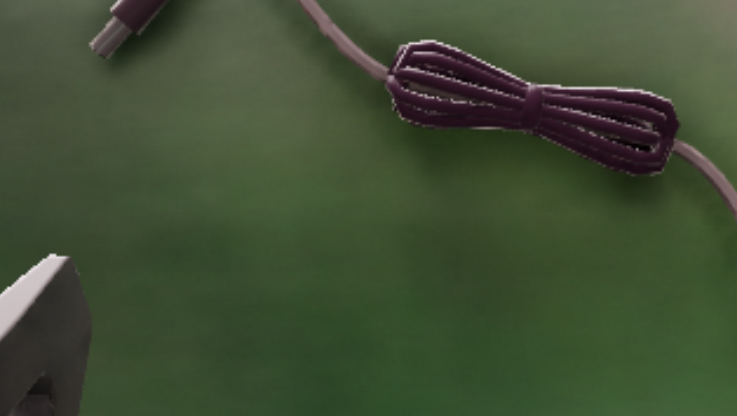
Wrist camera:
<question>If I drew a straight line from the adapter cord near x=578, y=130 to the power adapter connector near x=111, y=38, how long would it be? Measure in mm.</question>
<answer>116 millimetres.</answer>
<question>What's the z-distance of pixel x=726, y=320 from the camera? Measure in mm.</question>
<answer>242 millimetres.</answer>
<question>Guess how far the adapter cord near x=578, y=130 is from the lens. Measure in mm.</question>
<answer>233 millimetres.</answer>
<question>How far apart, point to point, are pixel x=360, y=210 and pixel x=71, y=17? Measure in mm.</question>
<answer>89 millimetres.</answer>
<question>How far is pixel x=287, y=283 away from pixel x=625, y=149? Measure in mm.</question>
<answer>87 millimetres.</answer>
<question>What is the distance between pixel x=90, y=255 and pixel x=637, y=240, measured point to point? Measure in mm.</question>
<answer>133 millimetres.</answer>
